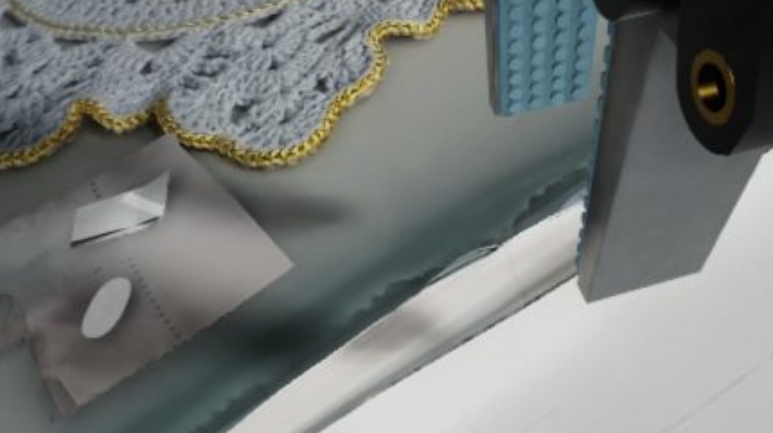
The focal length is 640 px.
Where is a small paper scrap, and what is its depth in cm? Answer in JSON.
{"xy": [139, 202], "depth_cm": 23.6}
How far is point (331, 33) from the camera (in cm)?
29.3
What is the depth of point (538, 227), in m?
0.188
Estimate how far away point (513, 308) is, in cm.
17.7
